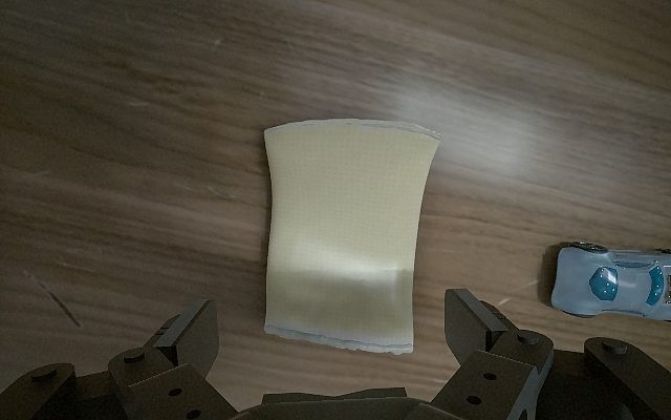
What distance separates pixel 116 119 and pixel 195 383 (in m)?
0.148

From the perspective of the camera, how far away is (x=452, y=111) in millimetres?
182

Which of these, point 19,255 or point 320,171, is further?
point 19,255

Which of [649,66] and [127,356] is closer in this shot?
[127,356]

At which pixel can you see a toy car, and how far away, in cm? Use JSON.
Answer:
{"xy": [614, 273], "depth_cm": 17.4}

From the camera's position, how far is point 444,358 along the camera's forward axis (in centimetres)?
20.0

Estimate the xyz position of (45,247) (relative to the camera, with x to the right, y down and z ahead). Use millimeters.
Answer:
(-141, 18, 188)

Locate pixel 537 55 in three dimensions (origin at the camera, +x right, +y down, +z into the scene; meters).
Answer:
(0.094, -0.072, 0.179)

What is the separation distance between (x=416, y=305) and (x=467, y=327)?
0.074m

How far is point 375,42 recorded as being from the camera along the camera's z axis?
176 mm

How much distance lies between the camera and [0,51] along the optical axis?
17.4cm

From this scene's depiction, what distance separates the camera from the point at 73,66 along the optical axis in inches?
6.91

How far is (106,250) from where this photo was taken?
0.618 feet

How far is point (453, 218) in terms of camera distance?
0.189 metres

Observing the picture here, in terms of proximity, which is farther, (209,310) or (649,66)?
(649,66)

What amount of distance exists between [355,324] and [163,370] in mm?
96

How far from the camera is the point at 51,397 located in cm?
8.4

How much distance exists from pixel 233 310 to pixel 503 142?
156 millimetres
